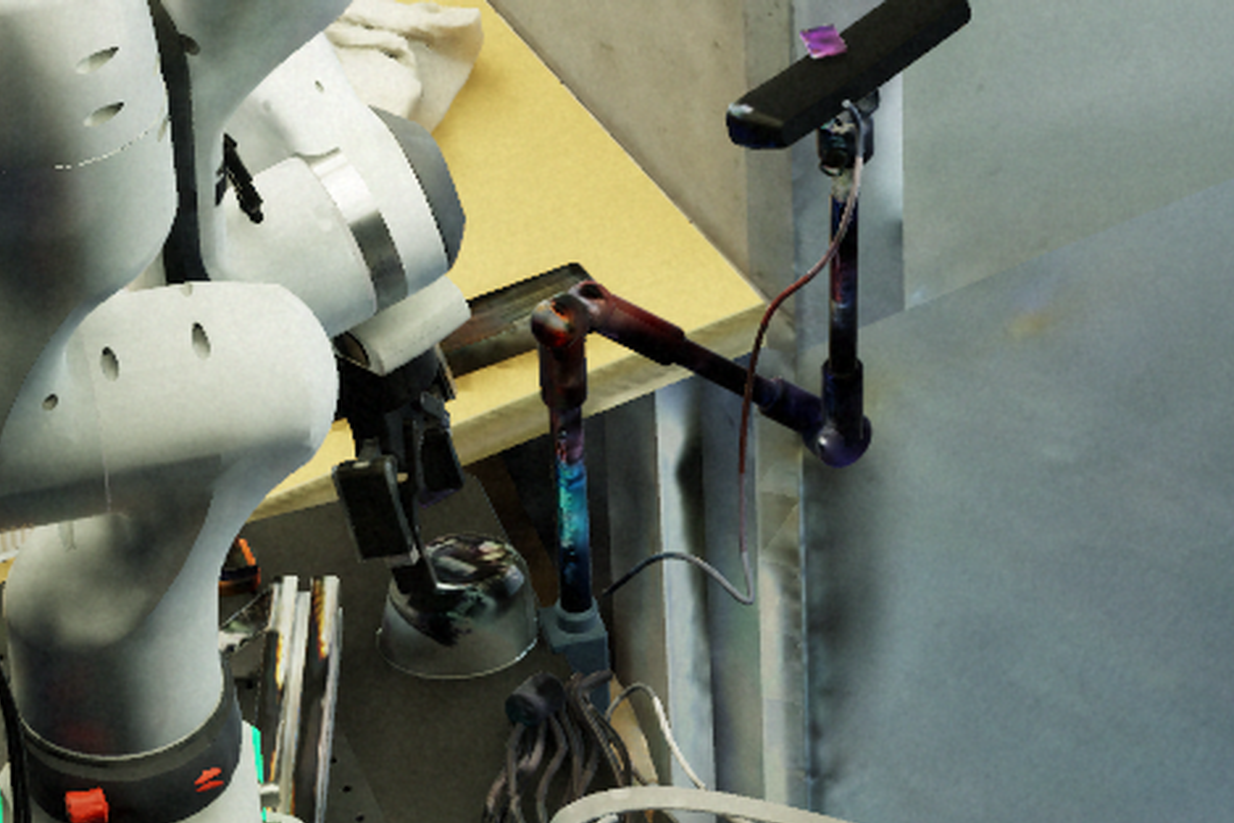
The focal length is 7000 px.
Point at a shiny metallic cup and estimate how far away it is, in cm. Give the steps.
Location: (493, 587)
Endpoints: (387, 607), (534, 607)
Size in pixels = 534 - 387 = 147 px
Physical size ≈ 8.4 cm
Depth = focal length * physical size / size in pixels = 7000 * 8.4 / 147 = 400.0 cm
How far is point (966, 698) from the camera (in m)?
4.726
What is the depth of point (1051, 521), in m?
4.662
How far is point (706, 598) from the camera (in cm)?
454.8
